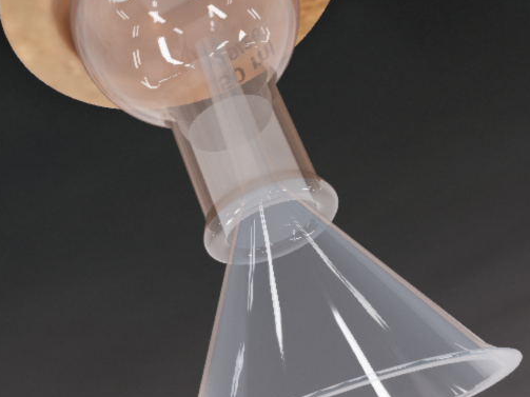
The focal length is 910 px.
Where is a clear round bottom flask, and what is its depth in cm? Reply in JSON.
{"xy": [207, 63], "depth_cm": 18.1}
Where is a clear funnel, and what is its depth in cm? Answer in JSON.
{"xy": [303, 392], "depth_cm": 13.6}
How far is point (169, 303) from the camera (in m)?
0.40
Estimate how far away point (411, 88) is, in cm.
31.2
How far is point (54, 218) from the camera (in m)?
0.32
